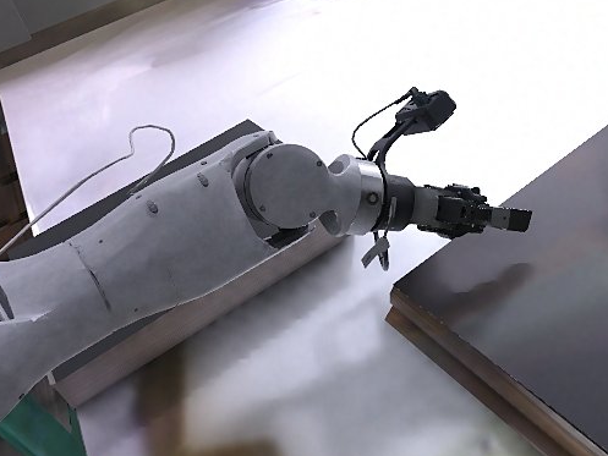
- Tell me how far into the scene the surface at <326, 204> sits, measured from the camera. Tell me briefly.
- About 20.0 inches.
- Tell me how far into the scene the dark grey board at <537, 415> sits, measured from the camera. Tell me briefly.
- About 19.1 inches.
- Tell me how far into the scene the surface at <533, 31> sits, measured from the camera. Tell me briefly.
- About 38.7 inches.
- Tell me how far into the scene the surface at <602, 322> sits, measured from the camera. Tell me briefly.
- About 20.5 inches.
